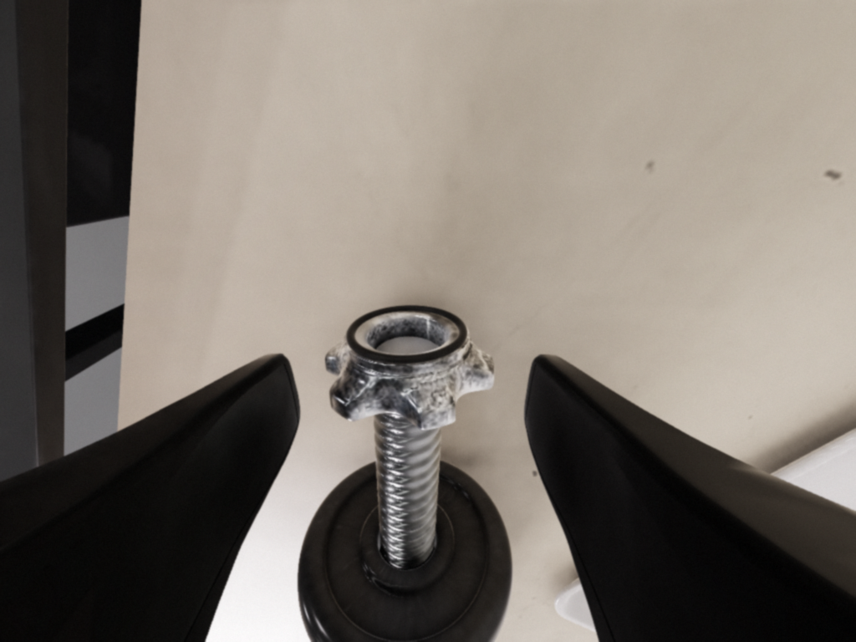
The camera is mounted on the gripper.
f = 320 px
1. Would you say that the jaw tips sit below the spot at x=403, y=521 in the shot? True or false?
false
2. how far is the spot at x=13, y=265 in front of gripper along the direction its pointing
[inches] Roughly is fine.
1
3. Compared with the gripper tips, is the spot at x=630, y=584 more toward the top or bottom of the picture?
bottom
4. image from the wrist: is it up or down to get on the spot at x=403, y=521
down
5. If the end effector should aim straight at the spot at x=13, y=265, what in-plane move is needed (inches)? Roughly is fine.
left by 5 and up by 1
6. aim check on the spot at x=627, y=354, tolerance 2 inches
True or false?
false
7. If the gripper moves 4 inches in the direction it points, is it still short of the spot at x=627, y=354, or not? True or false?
false
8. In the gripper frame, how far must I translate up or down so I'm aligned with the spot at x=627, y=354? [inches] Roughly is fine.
down by 1
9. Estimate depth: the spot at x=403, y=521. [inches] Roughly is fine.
5
